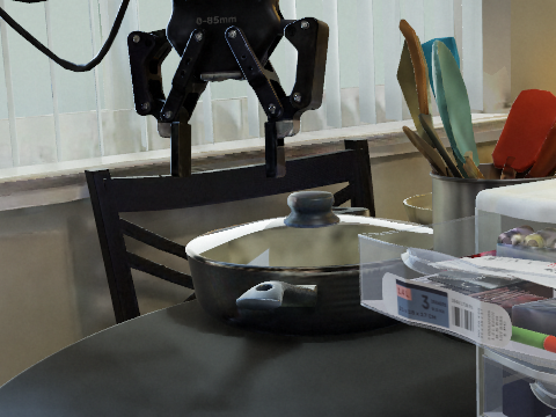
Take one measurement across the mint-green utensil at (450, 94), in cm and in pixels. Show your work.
True size ≈ 12.0 cm
Edges: (440, 41), (467, 174)
Apparent size = sqrt((467 - 440)^2 + (174 - 41)^2) = 136 px
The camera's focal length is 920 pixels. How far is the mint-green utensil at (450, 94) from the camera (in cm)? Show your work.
Distance from the camera = focal length * true size / apparent size = 920 * 12.0 / 136 = 81.2 cm
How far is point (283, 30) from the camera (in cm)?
61.2
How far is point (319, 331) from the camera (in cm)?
88.1
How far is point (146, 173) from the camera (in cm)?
132.0
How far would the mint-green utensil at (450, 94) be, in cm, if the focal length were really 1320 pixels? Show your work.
Distance from the camera = focal length * true size / apparent size = 1320 * 12.0 / 136 = 116.5 cm
